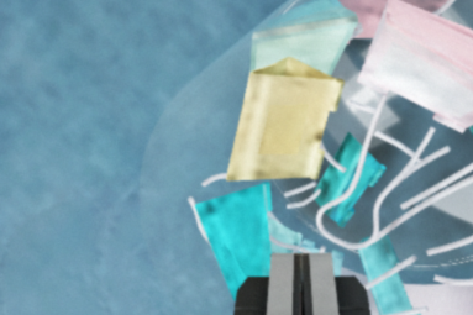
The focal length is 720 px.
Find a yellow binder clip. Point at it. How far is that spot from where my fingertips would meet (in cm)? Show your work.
Where the fingertips would meet: pixel (301, 305), depth ≈ 16.0 cm
Yellow binder clip: pixel (269, 150), depth ≈ 17.6 cm
Ahead = object depth − fingertip depth = 17.6 − 16.0 = 1.6 cm
Right of the fingertips ≈ -0.7 cm
Down from the fingertips ≈ -3.4 cm
Total distance = √(ahead² + right² + down²) = √(1.6² + (-0.7)² + (-3.4)²) = 3.8 cm
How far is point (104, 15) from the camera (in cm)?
23.2
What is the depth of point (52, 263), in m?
0.287
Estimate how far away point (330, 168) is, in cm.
20.3
